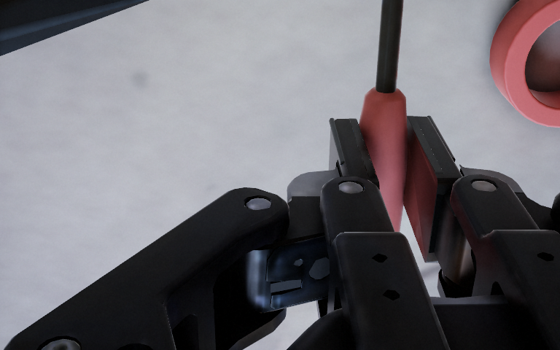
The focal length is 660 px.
Homework: given the wrist camera view, must the robot's hand move up or down to point directly at the red tape roll at [530, 19]?
A: down
B: up
B
What is the remaining forward travel for the fingers to reach the red tape roll at [530, 19]?
A: 2.4 inches
B: 1.3 inches
A
how much to nudge the hand left or right for the red tape roll at [530, 19]
A: 2.3 inches right
B: 2.3 inches left
A
